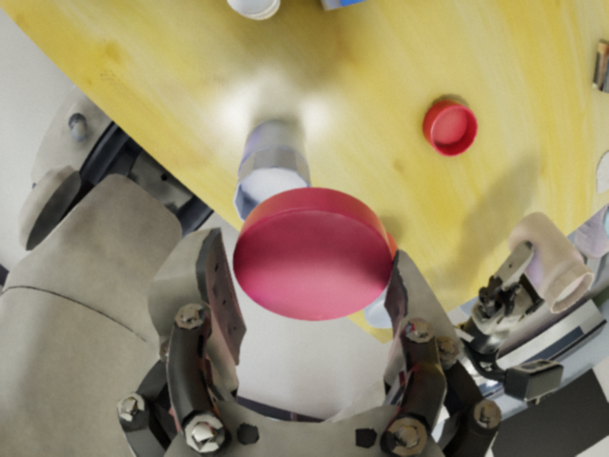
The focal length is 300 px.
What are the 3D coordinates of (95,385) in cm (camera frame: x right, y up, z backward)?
(-18.4, -13.8, -19.4)

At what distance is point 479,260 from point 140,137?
457 millimetres

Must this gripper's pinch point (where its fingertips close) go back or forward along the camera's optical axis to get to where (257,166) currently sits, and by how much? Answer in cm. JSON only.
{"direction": "forward", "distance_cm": 4.8}

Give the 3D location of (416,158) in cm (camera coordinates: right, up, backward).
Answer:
(11.2, 7.0, -28.0)

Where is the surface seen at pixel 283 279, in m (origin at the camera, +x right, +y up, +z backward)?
(-0.009, -0.021, -0.121)

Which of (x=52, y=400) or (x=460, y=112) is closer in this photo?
(x=52, y=400)

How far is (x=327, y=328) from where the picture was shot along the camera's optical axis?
1.650 m

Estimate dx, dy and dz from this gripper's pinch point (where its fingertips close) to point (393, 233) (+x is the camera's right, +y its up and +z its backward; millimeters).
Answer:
(101, 4, -212)

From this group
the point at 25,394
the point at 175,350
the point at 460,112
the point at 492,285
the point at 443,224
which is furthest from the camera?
the point at 443,224

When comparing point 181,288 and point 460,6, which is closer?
point 181,288

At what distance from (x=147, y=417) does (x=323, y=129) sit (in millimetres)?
246

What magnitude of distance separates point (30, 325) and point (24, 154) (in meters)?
1.157

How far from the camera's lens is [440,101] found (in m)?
0.240

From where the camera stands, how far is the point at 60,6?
0.480 ft

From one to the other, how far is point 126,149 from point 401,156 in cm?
78.7

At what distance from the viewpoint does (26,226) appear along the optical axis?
252mm

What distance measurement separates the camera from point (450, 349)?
0.076m

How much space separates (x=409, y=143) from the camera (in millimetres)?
269

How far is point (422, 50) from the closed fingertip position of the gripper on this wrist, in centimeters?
20.7

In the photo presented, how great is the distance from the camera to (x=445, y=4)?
0.603ft

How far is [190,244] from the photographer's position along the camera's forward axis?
0.297ft

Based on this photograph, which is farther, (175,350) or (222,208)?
(222,208)

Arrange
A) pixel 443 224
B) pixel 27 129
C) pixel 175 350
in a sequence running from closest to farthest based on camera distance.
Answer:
pixel 175 350 → pixel 443 224 → pixel 27 129

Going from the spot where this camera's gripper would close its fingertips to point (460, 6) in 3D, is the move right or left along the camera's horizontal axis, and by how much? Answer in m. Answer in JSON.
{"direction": "right", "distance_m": 0.131}

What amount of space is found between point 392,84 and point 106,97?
0.843 feet

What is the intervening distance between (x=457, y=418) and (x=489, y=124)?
0.293 metres

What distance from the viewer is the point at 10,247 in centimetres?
108.6
